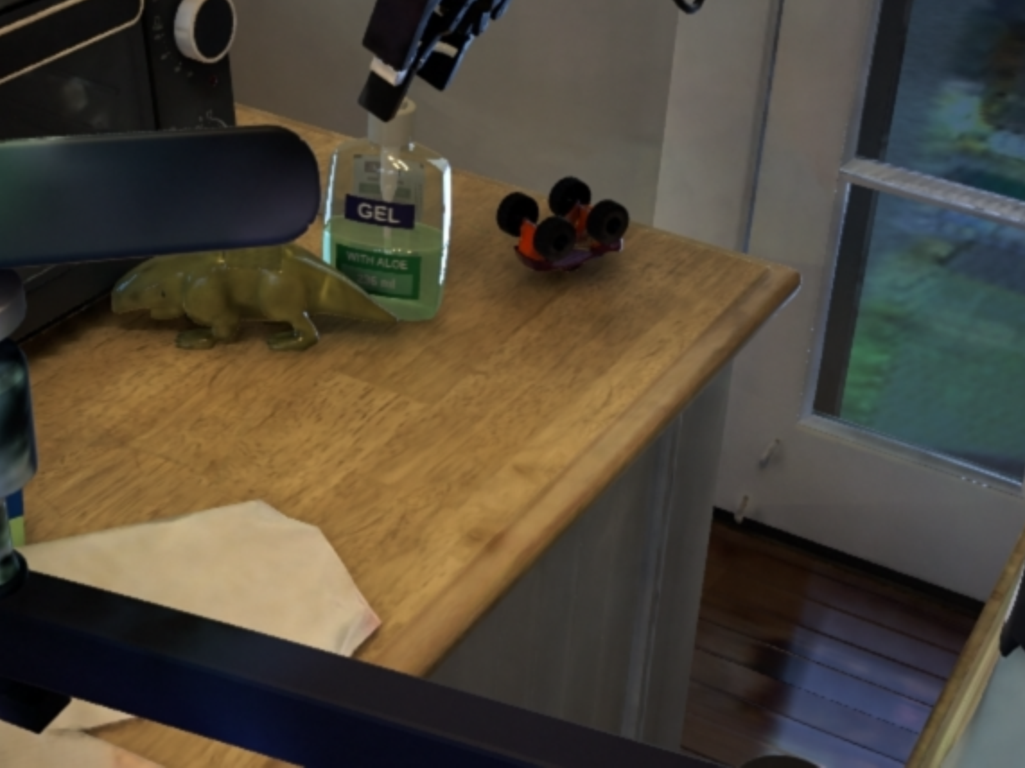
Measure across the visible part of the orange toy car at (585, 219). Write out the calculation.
Real size ≈ 6.8 cm
Edge pixels: (520, 238), (626, 208)
Size in pixels = √((626 - 520)² + (238 - 208)²) = 110 px
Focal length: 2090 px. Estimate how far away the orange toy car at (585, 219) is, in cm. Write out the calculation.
Depth = focal length × real size / size in pixels = 2090 × 6.8 / 110 = 129.2 cm
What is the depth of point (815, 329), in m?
2.512
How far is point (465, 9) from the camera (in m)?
1.127
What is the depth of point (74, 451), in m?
1.112
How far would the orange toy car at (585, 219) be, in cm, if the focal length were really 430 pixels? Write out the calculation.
Depth = focal length × real size / size in pixels = 430 × 6.8 / 110 = 26.6 cm
